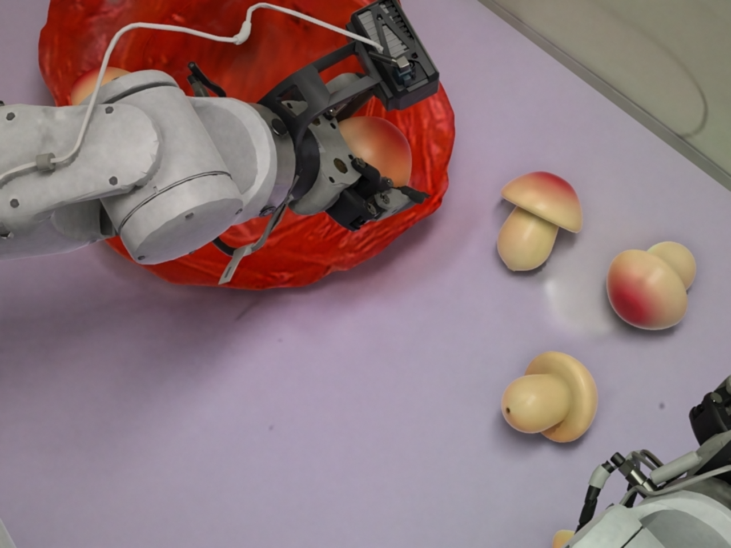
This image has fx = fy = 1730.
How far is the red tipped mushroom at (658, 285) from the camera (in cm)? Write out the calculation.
Physical span ≈ 6.8 cm
Edges: (608, 297), (694, 278)
Span in the image = √((694 − 608)² + (297 − 278)²) = 88 px
Depth = focal length × physical span / span in the image = 1730 × 6.8 / 88 = 133.7 cm
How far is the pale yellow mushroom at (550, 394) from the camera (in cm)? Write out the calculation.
Physical span ≈ 6.5 cm
Edges: (510, 383), (596, 407)
Span in the image = √((596 − 510)² + (407 − 383)²) = 89 px
Depth = focal length × physical span / span in the image = 1730 × 6.5 / 89 = 126.3 cm
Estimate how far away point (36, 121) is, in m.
1.01
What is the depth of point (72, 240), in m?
1.07
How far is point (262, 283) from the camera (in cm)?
131.5
